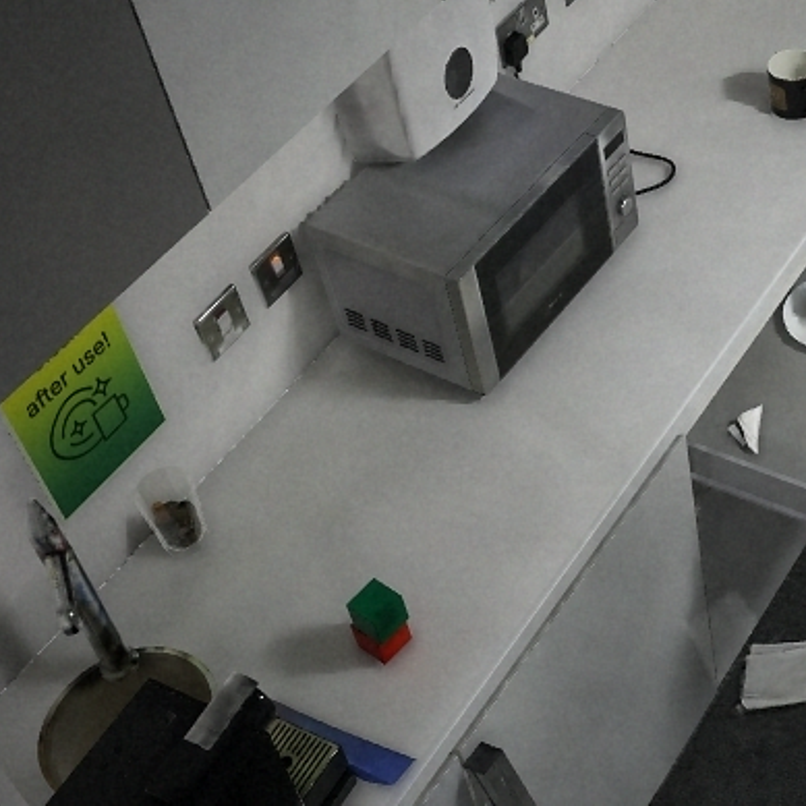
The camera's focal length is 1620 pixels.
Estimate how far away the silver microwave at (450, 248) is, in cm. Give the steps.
Actual size ≈ 51.1 cm
Endpoints: (364, 345), (584, 99)
Apparent size = sqrt((584 - 364)^2 + (345 - 99)^2) = 330 px
Distance from the camera = focal length * actual size / apparent size = 1620 * 51.1 / 330 = 250.9 cm
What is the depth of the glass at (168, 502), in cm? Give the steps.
Actual size ≈ 13.3 cm
Endpoints: (152, 470), (194, 553)
Apparent size = sqrt((194 - 152)^2 + (553 - 470)^2) = 93 px
Distance from the camera = focal length * actual size / apparent size = 1620 * 13.3 / 93 = 231.7 cm
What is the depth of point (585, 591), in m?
2.29
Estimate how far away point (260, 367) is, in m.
2.44
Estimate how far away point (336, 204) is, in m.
2.42
